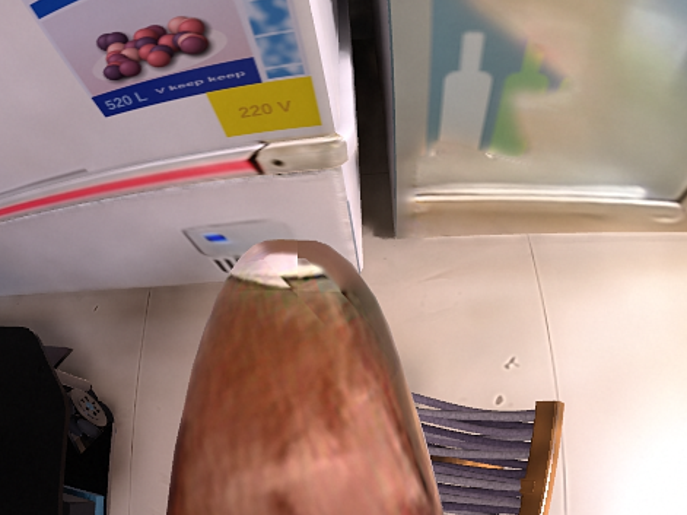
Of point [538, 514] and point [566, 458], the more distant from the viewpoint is point [566, 458].
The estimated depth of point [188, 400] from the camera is 15.8 centimeters.
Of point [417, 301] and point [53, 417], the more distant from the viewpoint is point [417, 301].
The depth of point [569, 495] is 56.4 centimeters.
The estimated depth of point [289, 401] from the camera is 13.9 centimeters.
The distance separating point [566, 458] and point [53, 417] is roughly 83.0 centimeters.
